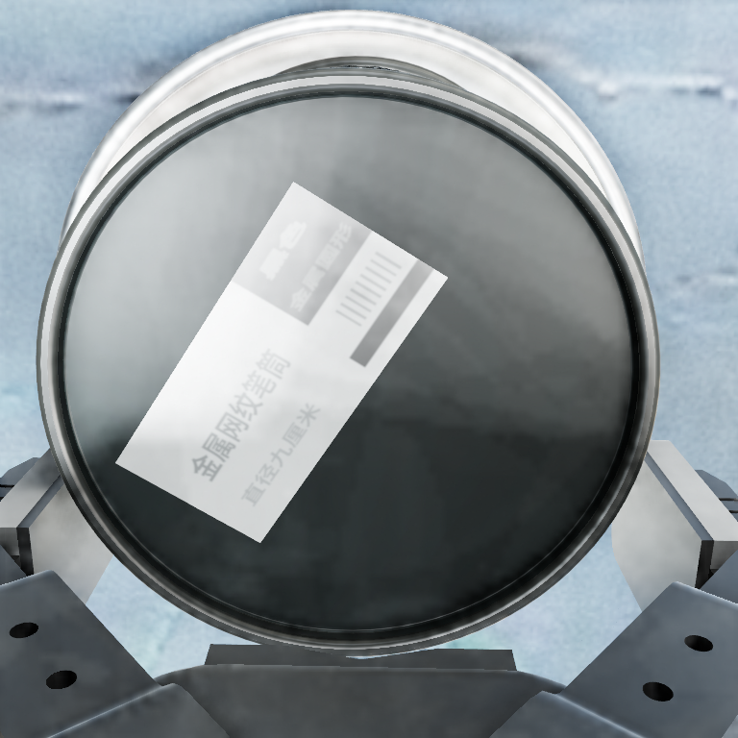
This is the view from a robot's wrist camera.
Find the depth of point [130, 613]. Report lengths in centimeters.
23.7 cm.

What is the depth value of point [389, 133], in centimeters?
10.7 cm.

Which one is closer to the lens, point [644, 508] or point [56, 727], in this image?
Point [56, 727].

